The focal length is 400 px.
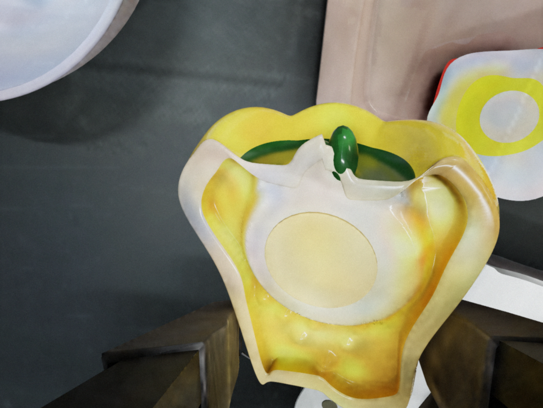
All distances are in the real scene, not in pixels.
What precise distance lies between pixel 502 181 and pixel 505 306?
0.203 feet

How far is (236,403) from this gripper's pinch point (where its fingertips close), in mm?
205

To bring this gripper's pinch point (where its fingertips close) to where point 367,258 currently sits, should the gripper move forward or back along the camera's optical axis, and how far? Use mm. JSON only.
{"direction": "back", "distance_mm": 24}

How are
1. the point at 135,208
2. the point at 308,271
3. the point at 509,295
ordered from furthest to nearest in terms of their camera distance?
the point at 135,208 > the point at 509,295 > the point at 308,271

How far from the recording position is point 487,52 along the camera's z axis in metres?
0.138

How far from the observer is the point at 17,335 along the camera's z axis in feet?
0.765

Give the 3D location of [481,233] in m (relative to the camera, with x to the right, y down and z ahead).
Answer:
(0.028, 0.004, 0.054)

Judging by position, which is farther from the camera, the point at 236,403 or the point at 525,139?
the point at 236,403

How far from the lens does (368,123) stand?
0.211ft

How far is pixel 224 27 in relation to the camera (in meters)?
0.154

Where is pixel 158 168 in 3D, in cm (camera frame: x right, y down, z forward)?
(-5.2, -1.6, 18.2)

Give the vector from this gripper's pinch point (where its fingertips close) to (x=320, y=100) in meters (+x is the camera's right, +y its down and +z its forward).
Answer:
(0.007, -0.067, 0.068)

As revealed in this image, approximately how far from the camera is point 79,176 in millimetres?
185

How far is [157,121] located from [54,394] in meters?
0.203

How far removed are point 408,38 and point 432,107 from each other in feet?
0.093

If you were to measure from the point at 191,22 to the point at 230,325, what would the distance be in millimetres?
125

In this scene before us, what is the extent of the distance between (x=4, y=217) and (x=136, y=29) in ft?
0.382

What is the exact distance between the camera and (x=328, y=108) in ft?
0.218

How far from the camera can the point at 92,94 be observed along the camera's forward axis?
0.547 feet

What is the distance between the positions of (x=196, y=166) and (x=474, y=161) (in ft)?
0.131

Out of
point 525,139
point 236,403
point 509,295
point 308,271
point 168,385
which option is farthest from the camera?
point 236,403

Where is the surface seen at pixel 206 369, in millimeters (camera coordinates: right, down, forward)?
(-9, 24, 58)

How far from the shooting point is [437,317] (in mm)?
62

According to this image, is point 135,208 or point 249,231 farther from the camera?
point 135,208

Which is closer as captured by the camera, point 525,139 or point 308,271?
point 308,271

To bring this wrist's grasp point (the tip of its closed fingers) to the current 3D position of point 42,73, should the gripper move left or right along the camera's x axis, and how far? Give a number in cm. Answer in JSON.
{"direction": "left", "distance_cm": 8.4}

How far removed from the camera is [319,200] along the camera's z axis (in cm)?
5.9
